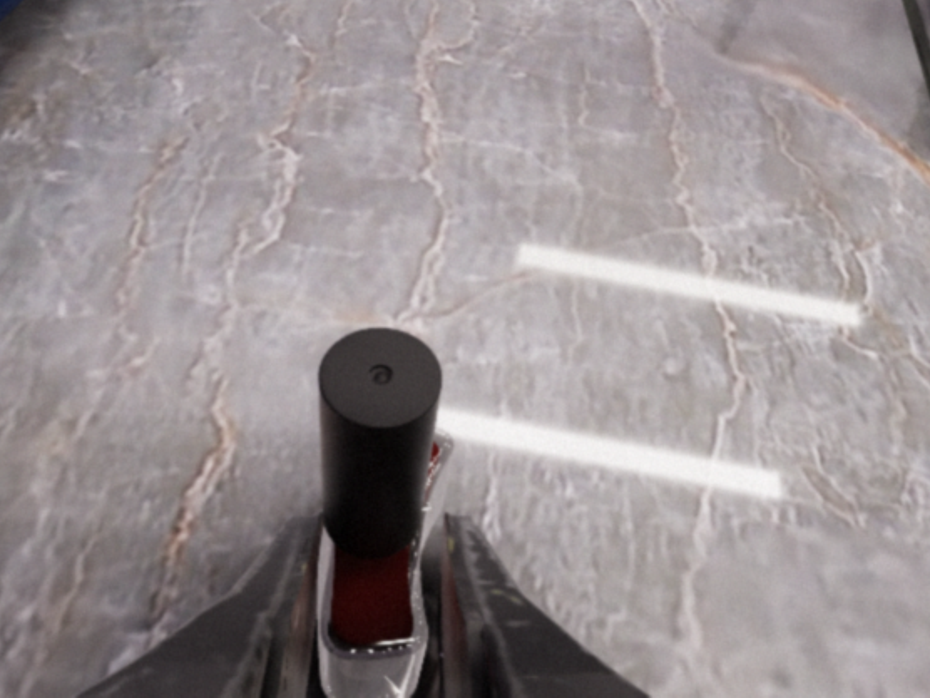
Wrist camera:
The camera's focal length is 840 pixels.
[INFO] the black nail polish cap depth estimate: 10 cm.
